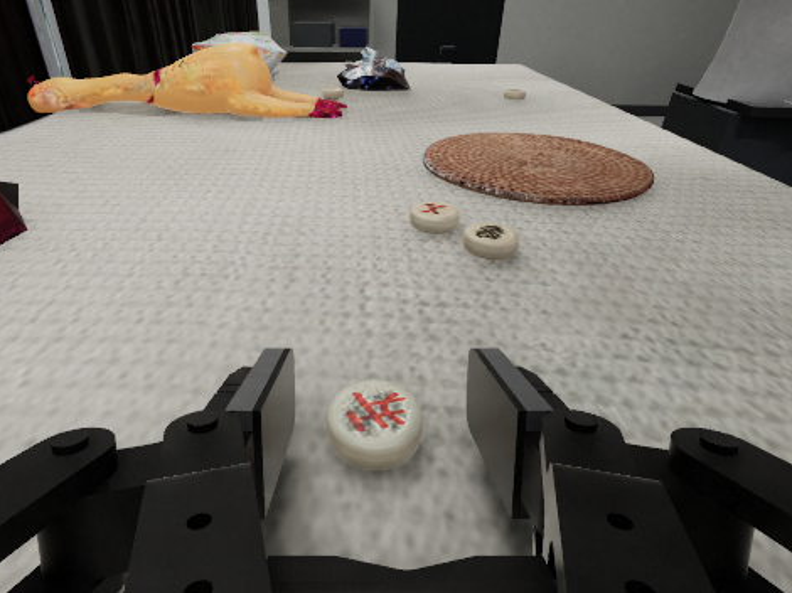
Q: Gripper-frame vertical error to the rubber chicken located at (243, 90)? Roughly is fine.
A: 14 cm up.
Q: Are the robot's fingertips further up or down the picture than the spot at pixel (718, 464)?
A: Up.
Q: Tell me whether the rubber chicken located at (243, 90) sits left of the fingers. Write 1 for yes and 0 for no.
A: 1
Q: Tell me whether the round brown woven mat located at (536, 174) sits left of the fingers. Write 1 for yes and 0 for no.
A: 0
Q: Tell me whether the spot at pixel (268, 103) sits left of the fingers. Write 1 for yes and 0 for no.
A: 1
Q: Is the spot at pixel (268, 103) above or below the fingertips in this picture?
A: Above.
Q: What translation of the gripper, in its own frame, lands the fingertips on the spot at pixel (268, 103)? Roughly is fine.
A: 10 cm left, 13 cm up, 37 cm forward.
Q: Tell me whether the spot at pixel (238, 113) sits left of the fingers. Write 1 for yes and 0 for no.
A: 1
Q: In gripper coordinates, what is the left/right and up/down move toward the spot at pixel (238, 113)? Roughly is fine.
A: 13 cm left, 12 cm up.
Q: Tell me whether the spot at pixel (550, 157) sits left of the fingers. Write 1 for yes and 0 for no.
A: 0
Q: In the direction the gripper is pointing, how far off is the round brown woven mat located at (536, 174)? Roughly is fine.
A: 21 cm forward.
